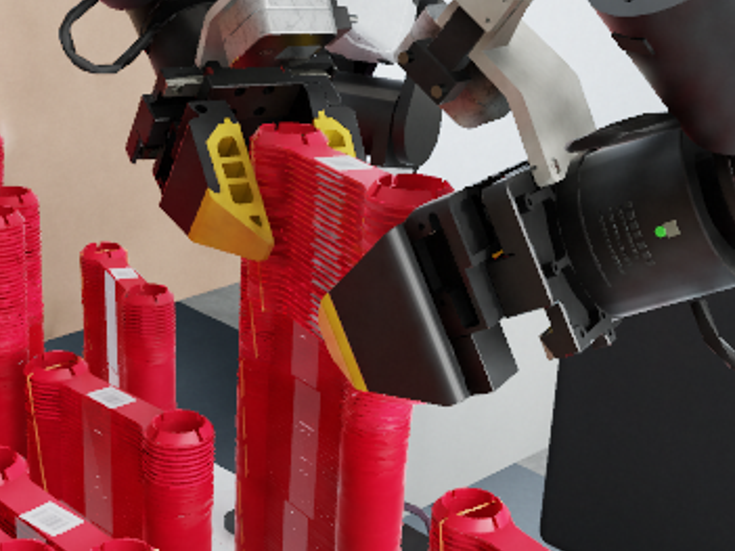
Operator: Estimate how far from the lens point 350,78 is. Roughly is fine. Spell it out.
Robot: eighty-one centimetres
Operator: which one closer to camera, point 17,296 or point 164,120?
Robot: point 164,120
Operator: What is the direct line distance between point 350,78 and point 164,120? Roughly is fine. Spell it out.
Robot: thirty-one centimetres
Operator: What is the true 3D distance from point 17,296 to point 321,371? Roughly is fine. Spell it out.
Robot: nineteen centimetres
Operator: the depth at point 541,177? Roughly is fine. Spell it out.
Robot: thirty-five centimetres
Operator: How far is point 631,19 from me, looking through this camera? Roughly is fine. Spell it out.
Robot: twenty-seven centimetres
